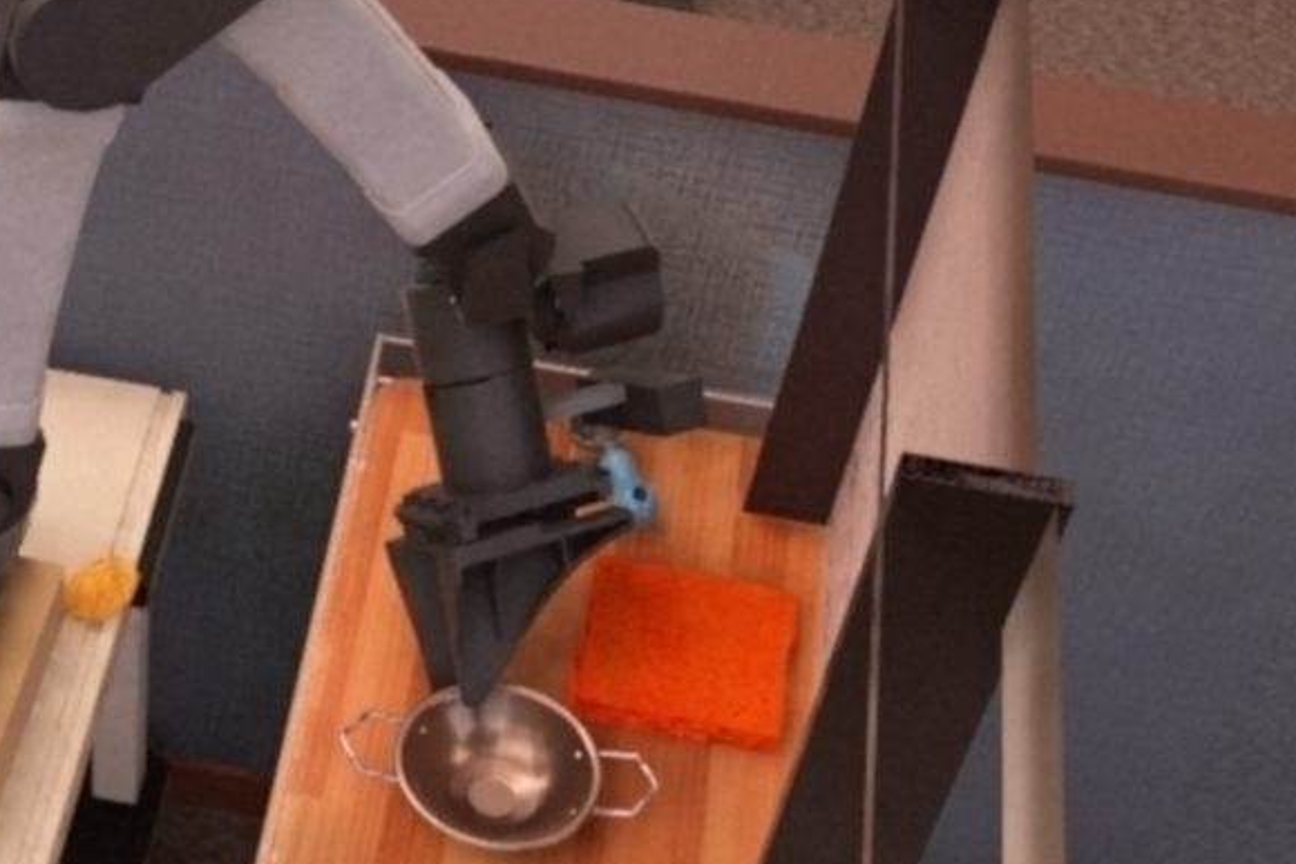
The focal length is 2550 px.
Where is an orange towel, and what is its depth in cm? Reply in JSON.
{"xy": [649, 655], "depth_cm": 132.1}
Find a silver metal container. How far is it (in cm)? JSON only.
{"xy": [506, 771], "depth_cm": 127.3}
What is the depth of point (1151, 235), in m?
1.330
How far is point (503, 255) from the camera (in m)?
1.166
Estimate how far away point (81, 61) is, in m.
0.988
